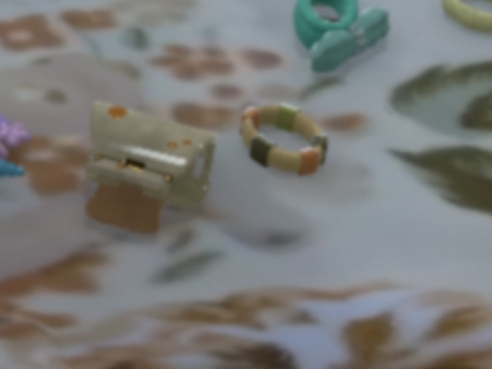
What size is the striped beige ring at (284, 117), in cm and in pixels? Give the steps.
Real size: about 2.9 cm
Opposite edges: (239, 127), (327, 147)
Size in pixels = sqrt((327 - 239)^2 + (147 - 127)^2) = 90 px
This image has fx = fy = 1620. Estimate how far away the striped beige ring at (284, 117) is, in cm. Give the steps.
Depth = focal length * real size / size in pixels = 1620 * 2.9 / 90 = 52.2 cm
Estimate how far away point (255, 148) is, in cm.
52.2
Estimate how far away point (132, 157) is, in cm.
48.5
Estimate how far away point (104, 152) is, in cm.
48.6
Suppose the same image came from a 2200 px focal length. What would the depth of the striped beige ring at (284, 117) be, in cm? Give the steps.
Depth = focal length * real size / size in pixels = 2200 * 2.9 / 90 = 70.9 cm
